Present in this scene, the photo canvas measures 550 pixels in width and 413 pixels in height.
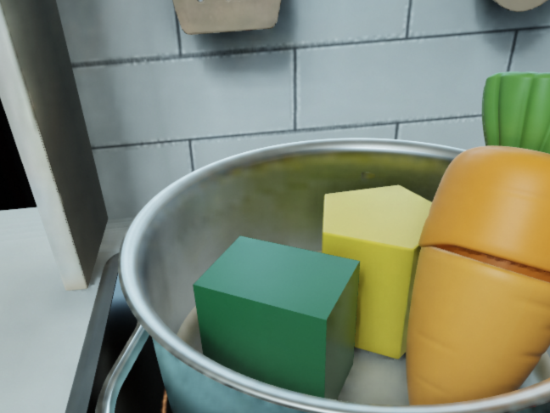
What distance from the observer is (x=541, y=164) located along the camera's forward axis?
11.4cm

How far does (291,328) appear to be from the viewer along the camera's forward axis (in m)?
0.123

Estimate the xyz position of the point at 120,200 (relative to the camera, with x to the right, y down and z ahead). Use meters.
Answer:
(-0.076, -0.003, 0.252)

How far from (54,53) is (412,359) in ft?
0.553

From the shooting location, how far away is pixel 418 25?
0.234m

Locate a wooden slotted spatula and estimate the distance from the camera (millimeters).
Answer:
(202, 11), 197 millimeters

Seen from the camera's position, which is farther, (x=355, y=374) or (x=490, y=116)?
(x=355, y=374)

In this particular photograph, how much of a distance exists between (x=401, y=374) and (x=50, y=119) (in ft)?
0.480

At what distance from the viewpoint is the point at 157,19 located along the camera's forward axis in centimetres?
21.8

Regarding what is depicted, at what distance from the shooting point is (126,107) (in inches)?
9.14

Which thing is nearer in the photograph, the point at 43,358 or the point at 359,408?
the point at 359,408

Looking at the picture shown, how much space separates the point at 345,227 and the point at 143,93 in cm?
12.6

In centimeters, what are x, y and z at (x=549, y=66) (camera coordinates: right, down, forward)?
(12.6, -6.3, 25.1)

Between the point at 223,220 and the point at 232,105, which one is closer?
the point at 223,220

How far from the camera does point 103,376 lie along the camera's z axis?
15.7cm

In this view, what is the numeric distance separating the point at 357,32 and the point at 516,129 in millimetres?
125

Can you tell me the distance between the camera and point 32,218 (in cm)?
25.9

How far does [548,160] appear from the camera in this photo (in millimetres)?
115
